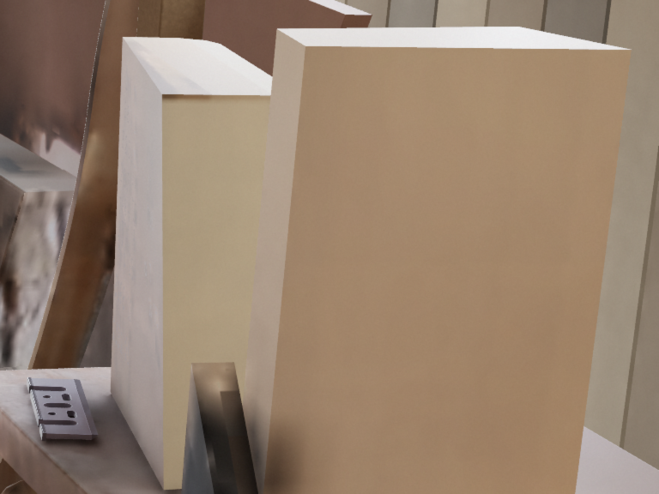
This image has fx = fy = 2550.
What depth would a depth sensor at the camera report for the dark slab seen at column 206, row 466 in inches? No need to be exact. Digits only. 44
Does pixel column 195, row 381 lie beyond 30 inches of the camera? yep
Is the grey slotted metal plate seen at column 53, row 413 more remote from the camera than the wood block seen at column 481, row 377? yep
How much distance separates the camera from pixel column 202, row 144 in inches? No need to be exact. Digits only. 49
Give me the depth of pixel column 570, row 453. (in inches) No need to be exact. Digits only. 46
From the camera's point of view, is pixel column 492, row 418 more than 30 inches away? yep
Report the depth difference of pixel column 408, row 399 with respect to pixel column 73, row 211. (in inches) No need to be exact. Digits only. -31
